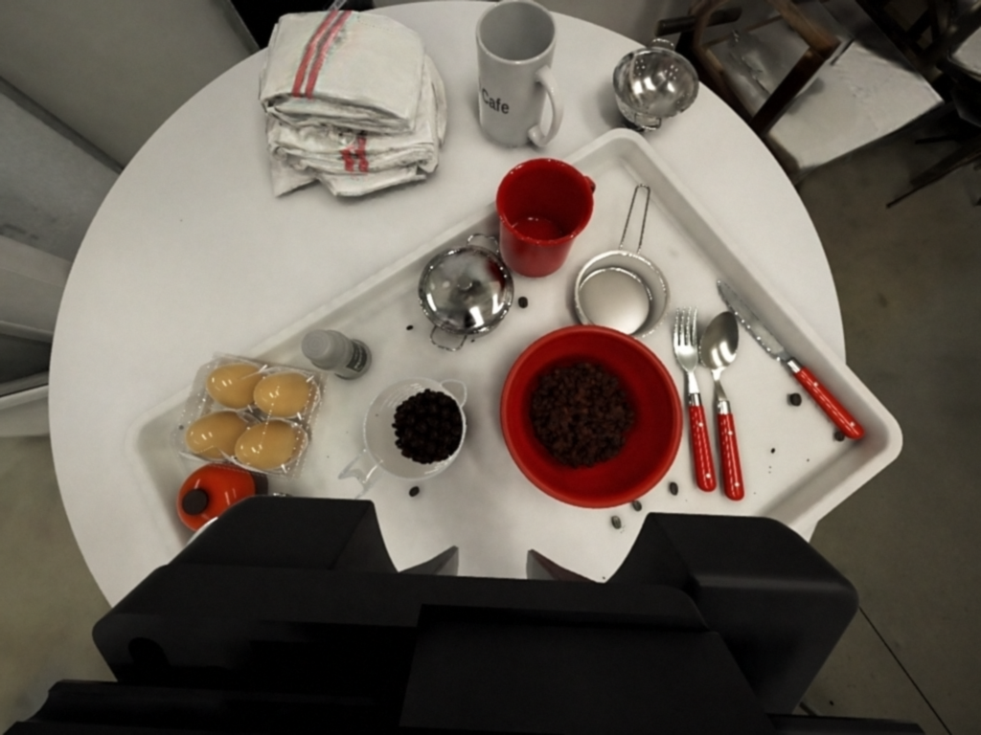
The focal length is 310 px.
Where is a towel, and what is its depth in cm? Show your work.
Location: (367, 70)
Endpoints: (264, 64), (422, 75)
Apparent size = √((422 - 264)² + (75 - 64)²) = 158 px
True size ≈ 17.9 cm
Distance from the camera = focal length · true size / apparent size = 310 · 17.9 / 158 = 35.1 cm
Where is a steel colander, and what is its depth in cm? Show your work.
Location: (655, 68)
Endpoints: (618, 107), (687, 60)
Apparent size = √((687 - 618)² + (107 - 60)²) = 83 px
True size ≈ 9.7 cm
Distance from the camera = focal length · true size / apparent size = 310 · 9.7 / 83 = 36.2 cm
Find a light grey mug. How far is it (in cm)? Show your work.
Location: (506, 94)
Endpoints: (478, 75), (551, 71)
Apparent size = √((551 - 478)² + (75 - 71)²) = 73 px
True size ≈ 8.0 cm
Distance from the camera = focal length · true size / apparent size = 310 · 8.0 / 73 = 34.0 cm
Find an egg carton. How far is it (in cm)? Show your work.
Location: (248, 434)
Endpoints: (238, 470), (260, 359)
Apparent size = √((260 - 238)² + (470 - 359)²) = 113 px
True size ≈ 10.5 cm
Distance from the camera = focal length · true size / apparent size = 310 · 10.5 / 113 = 28.8 cm
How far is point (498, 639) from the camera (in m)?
0.029
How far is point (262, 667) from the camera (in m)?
0.032
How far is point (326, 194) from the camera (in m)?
0.391
